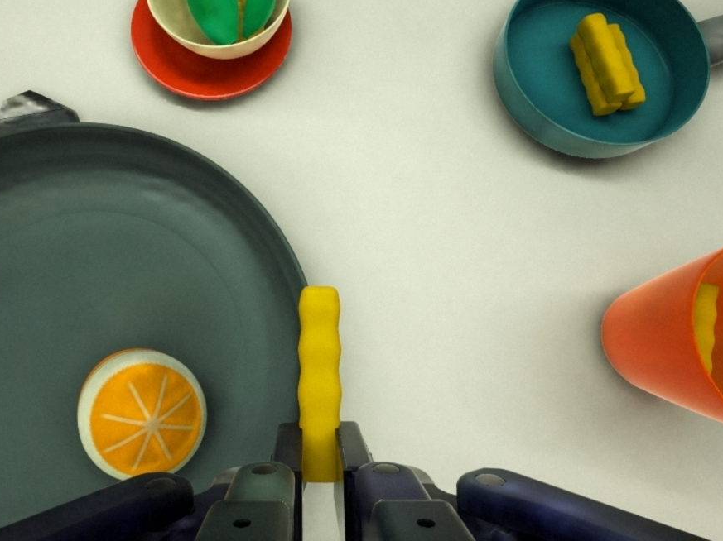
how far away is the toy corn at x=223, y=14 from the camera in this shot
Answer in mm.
That's 253 mm.

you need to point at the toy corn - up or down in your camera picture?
I'd say up.

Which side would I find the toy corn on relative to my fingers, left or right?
From what I can see, left.

